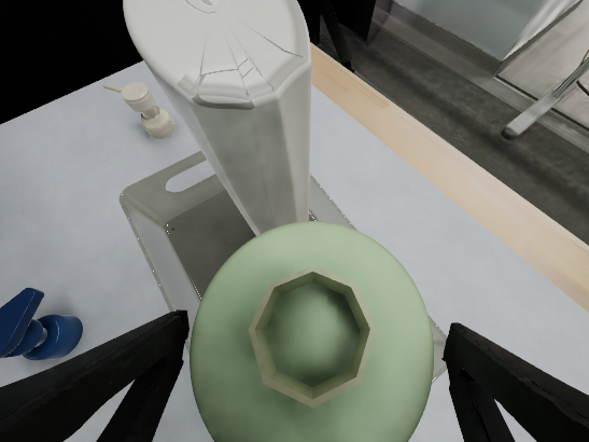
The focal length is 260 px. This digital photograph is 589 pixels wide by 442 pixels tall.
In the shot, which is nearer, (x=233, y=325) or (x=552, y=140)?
(x=233, y=325)

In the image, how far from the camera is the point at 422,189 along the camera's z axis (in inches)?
11.94

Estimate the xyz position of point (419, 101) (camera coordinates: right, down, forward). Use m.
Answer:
(0.581, -0.548, 1.133)

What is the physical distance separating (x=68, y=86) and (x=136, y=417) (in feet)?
5.301

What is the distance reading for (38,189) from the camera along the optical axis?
1.111 feet

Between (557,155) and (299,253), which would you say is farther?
(557,155)

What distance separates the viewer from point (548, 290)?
0.248 m

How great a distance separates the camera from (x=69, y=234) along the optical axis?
312mm

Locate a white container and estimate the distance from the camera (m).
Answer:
(256, 130), 0.082 m

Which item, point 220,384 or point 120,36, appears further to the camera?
point 120,36

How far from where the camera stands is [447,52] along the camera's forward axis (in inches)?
49.47

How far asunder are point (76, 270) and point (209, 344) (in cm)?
28.7

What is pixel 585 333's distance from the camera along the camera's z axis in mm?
231

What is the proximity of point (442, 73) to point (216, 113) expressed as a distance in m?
1.516

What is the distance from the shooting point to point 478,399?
0.236ft

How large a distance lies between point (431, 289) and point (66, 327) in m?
0.340

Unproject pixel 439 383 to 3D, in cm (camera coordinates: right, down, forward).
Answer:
(13.1, 14.3, 22.7)

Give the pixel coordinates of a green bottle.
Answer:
(275,318)

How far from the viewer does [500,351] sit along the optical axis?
0.214 ft
